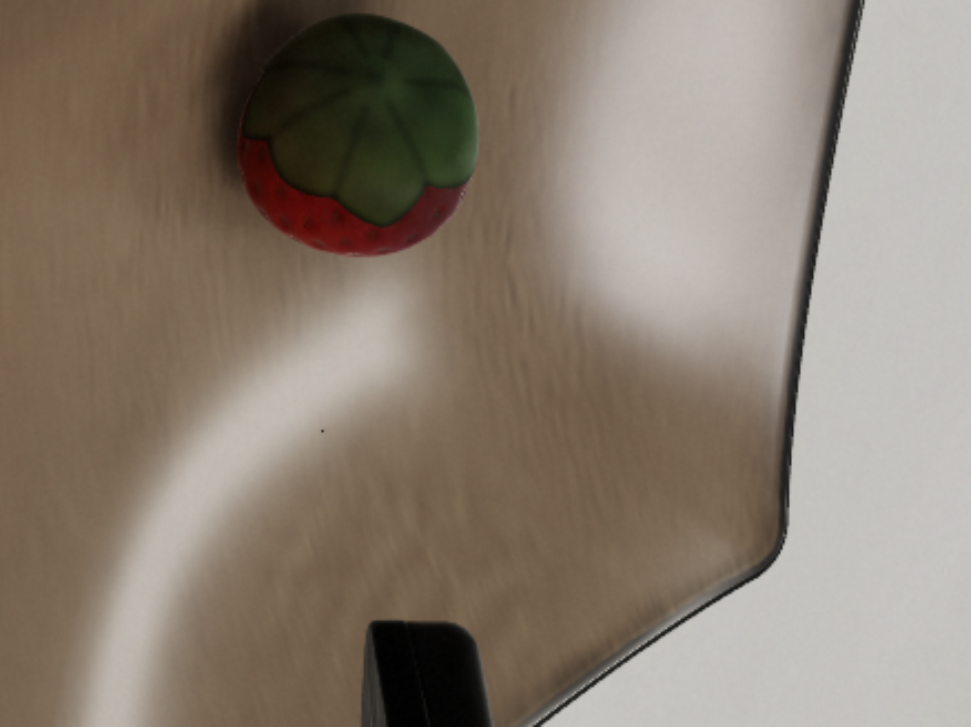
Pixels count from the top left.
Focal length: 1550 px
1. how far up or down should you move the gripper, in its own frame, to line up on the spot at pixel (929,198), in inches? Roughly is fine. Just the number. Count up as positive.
-5
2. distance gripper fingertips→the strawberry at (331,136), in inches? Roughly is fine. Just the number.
4
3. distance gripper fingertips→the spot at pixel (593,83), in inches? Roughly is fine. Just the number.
7
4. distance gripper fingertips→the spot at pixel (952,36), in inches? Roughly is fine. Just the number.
16
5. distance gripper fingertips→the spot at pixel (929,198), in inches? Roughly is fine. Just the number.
17
